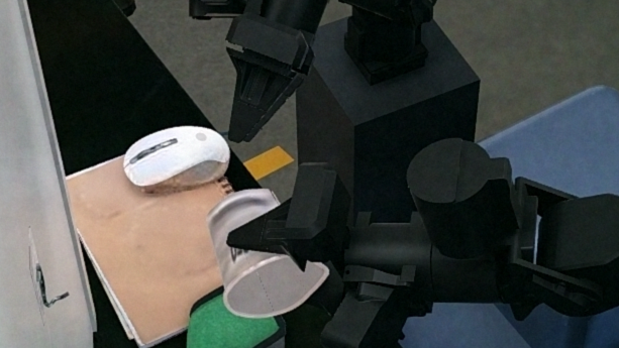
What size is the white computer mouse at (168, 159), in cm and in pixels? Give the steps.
Actual span ≈ 9.9 cm
Edge pixels: (125, 171), (227, 145)
Span in pixels = √((227 - 125)² + (171 - 145)²) = 105 px
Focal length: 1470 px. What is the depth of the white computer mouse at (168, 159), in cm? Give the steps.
Depth = focal length × actual span / span in pixels = 1470 × 9.9 / 105 = 138.6 cm
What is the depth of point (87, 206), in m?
1.37
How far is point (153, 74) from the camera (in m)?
1.49
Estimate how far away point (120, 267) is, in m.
1.32
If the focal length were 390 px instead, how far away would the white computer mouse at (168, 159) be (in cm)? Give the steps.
Depth = focal length × actual span / span in pixels = 390 × 9.9 / 105 = 36.8 cm
